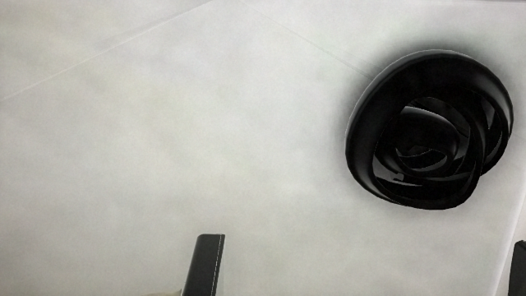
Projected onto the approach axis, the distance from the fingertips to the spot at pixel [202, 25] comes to 18 mm.
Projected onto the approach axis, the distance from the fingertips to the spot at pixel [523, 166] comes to 27 mm.
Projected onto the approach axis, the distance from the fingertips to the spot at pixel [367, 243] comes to 33 mm.
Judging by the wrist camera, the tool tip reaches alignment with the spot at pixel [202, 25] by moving up.
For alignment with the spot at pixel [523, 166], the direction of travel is right.
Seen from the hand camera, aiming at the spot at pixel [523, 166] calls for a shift up.
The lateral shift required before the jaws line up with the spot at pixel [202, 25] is 44 mm left.
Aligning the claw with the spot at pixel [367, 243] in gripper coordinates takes 8 mm right and 14 mm down.
